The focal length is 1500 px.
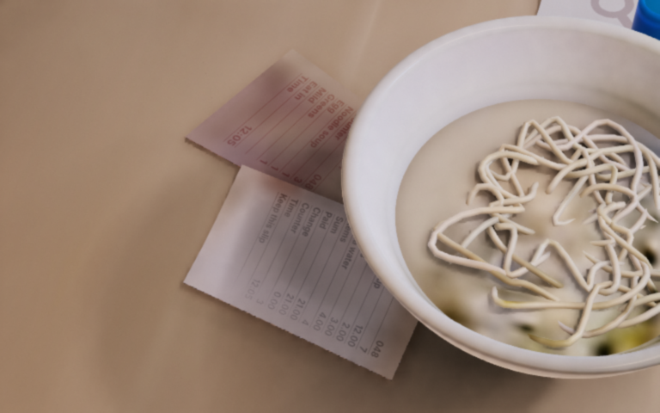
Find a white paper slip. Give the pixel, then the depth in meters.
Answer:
(307, 278), 0.780 meters

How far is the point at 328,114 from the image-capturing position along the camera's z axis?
0.846 metres

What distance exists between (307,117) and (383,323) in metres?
0.141

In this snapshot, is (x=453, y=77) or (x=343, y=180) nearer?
(x=343, y=180)

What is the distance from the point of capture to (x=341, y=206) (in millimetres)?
804

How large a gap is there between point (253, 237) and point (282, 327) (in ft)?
0.190

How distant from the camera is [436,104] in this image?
2.478ft

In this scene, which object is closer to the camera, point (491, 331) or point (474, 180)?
point (491, 331)

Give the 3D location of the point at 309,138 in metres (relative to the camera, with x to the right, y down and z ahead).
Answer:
(-0.011, -0.038, 0.835)

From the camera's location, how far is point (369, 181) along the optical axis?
28.04 inches

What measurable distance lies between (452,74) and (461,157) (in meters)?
0.042

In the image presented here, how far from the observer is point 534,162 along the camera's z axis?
742mm

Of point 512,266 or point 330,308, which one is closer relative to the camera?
point 512,266

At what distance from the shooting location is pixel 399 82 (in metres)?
0.734

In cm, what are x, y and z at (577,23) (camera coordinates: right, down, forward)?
(12.4, -9.2, 75.6)

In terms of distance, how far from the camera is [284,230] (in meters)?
0.797

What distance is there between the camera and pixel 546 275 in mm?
703

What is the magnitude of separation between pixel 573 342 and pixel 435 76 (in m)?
0.155
